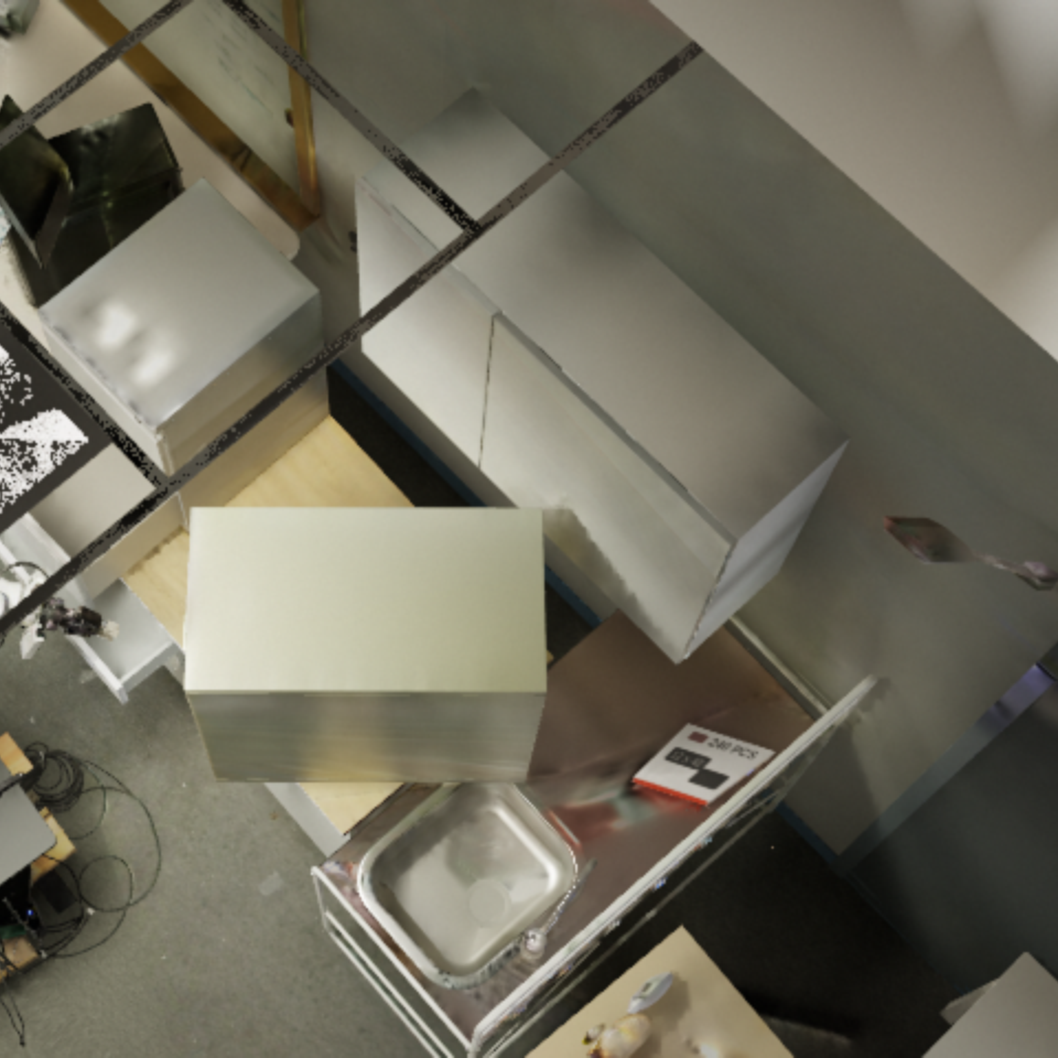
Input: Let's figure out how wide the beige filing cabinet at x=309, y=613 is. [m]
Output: Looks like 0.71 metres.
